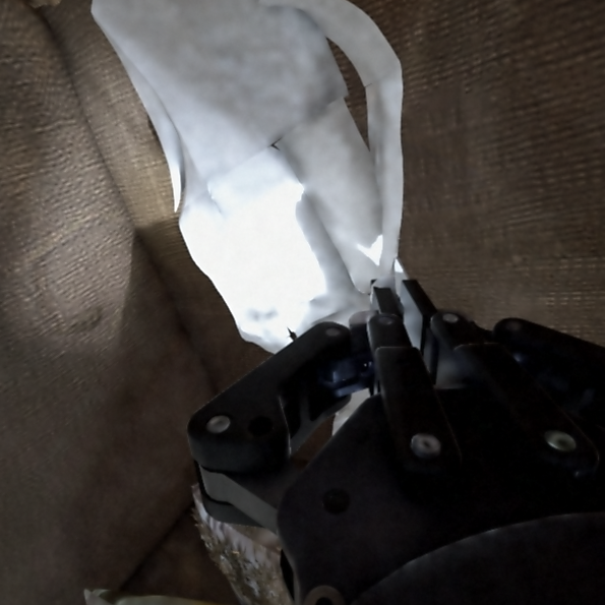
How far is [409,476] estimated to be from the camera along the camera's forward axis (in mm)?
68

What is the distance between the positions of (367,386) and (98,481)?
30.4 cm

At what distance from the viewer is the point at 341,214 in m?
0.206

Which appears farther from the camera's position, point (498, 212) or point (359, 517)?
point (498, 212)

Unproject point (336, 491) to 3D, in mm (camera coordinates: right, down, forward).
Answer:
(6, 35, 71)

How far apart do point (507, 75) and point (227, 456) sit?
0.246 metres

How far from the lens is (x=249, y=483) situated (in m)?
0.081

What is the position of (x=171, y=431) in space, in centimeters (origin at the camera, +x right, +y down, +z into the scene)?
(-13.0, 12.8, 37.9)

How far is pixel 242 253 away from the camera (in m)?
0.229

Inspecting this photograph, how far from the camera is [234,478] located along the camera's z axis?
83mm

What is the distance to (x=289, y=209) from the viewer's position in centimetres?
21.9

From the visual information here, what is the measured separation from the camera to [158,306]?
0.367 metres

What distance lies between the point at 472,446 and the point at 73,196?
13.30 inches

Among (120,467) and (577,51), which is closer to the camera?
(577,51)

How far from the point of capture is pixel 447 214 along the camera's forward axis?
240mm

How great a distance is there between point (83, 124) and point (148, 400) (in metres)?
0.251

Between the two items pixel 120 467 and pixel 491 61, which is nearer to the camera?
pixel 491 61
